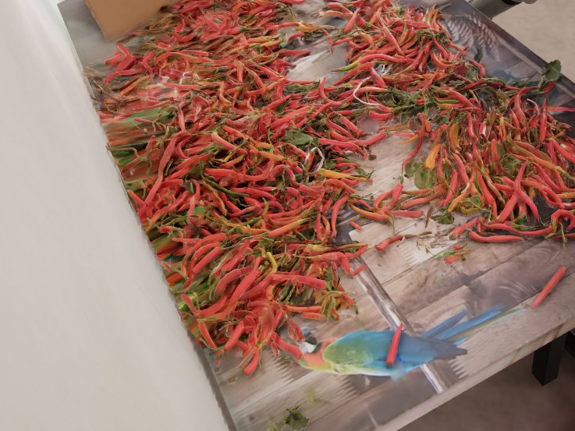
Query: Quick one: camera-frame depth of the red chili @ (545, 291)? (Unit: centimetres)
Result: Roughly 82.1 cm
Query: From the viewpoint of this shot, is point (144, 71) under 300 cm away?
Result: Yes
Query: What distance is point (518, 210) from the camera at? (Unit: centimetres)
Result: Roughly 90.0 cm
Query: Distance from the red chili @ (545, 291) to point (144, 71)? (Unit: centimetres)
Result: Roughly 86.3 cm
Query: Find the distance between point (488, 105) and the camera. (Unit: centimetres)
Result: Roughly 103.9 cm
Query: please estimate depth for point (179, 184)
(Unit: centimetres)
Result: Roughly 102.1 cm
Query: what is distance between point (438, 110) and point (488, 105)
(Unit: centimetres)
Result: Roughly 7.8 cm
